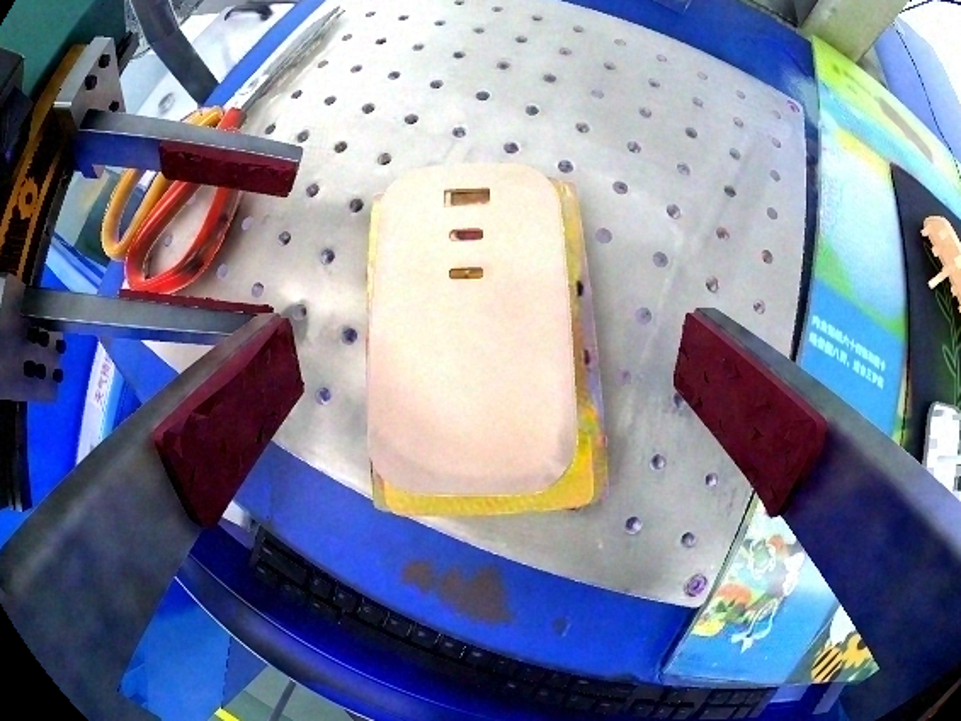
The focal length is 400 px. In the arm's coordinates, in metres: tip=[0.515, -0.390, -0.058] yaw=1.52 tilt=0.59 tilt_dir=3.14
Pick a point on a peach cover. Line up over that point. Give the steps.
Peach cover: pixel (451, 408)
Going straight down, the gripper lands at: (491, 367)
Gap right in the picture ~ -0.009 m
Gap up in the picture ~ -0.010 m
Picture right, in the arm's axes = (cos(yaw), sin(yaw)) = (cos(1.52), sin(1.52)) = (0.051, 0.999)
Picture up, in the arm's axes = (-sin(yaw), cos(yaw)) = (-0.999, 0.051)
Move = gap right * picture right + gap up * picture up = -0.009 * (0.051, 0.999) + (-0.010) * (-0.999, 0.051) = (0.010, -0.010) m
Target = tip + move = (0.515, -0.390) + (0.010, -0.010) = (0.525, -0.400) m
Length of the move = sqrt(0.010**2 + (-0.010)**2) = 0.014 m
Lined up before moving (within 0.02 m)? 0.014 < 0.02, so yes
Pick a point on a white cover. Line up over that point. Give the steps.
White cover: pixel (944, 419)
Going straight down, the gripper lands at: (491, 367)
Gap right in the picture ~ 0.250 m
Gap up in the picture ~ -0.045 m
Picture right, in the arm's axes = (cos(yaw), sin(yaw)) = (cos(1.52), sin(1.52)) = (0.051, 0.999)
Picture up, in the arm's axes = (-sin(yaw), cos(yaw)) = (-0.999, 0.051)
Move = gap right * picture right + gap up * picture up = 0.250 * (0.051, 0.999) + (-0.045) * (-0.999, 0.051) = (0.058, 0.247) m
Target = tip + move = (0.515, -0.390) + (0.058, 0.247) = (0.573, -0.143) m
Length of the move = sqrt(0.058**2 + 0.247**2) = 0.254 m
Lined up before moving (within 0.02 m)? 0.254 >= 0.02, so no
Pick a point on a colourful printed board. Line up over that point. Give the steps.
Colourful printed board: pixel (871, 329)
Going straight down, the gripper lands at: (491, 367)
Gap right in the picture ~ 0.182 m
Gap up in the picture ~ 0.010 m
Picture right, in the arm's axes = (cos(yaw), sin(yaw)) = (cos(1.52), sin(1.52)) = (0.051, 0.999)
Picture up, in the arm's axes = (-sin(yaw), cos(yaw)) = (-0.999, 0.051)
Move = gap right * picture right + gap up * picture up = 0.182 * (0.051, 0.999) + 0.010 * (-0.999, 0.051) = (-0.001, 0.182) m
Target = tip + move = (0.515, -0.390) + (-0.001, 0.182) = (0.514, -0.208) m
Length of the move = sqrt((-0.001)**2 + 0.182**2) = 0.182 m
Lined up before moving (within 0.02 m)? 0.182 >= 0.02, so no
